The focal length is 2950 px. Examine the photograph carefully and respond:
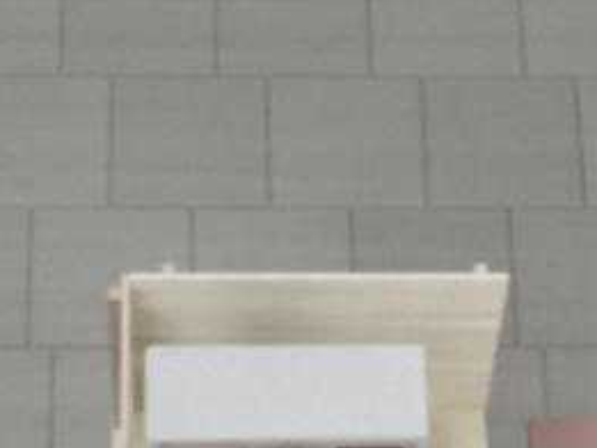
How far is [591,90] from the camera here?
19.161 ft

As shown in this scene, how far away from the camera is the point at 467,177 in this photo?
572.5cm

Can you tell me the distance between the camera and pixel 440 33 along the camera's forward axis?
19.359 ft

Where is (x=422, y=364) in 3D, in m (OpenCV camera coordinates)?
(0.166, 0.189, 3.972)

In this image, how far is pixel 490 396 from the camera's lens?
5.476m

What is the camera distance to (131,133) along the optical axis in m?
5.754

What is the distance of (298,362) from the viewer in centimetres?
396.8

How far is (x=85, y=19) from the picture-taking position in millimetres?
5891

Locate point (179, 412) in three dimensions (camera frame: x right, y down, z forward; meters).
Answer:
(-0.158, 0.251, 3.923)

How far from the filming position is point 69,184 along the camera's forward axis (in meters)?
5.690

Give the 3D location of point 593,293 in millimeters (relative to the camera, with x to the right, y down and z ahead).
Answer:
(561, 132, 5598)

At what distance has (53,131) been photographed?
5.751m
